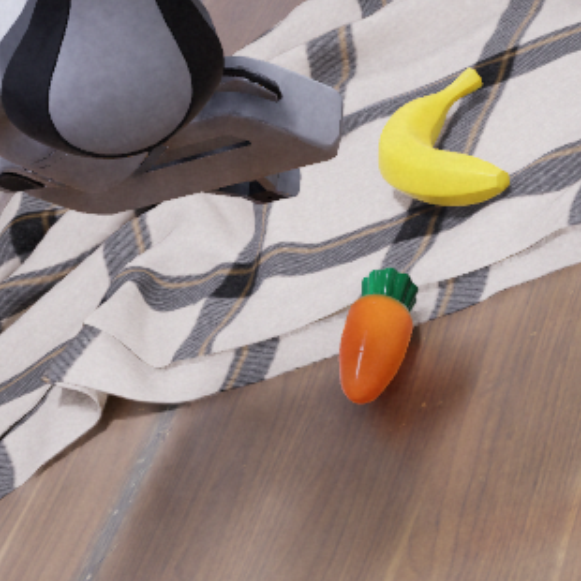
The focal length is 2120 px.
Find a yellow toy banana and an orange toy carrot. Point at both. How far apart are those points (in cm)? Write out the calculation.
Yellow toy banana: pixel (407, 139), depth ≈ 137.4 cm
Orange toy carrot: pixel (364, 364), depth ≈ 120.7 cm
Offset in the image plane ≈ 13.8 cm
Depth offset = 137.4 - 120.7 = 16.7 cm
Distance = √(offset in the image plane² + depth offset²) = √(13.8² + 16.7²) = 21.7 cm
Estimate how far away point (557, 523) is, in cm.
103.2
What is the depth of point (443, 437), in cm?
115.2
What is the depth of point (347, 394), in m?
1.21
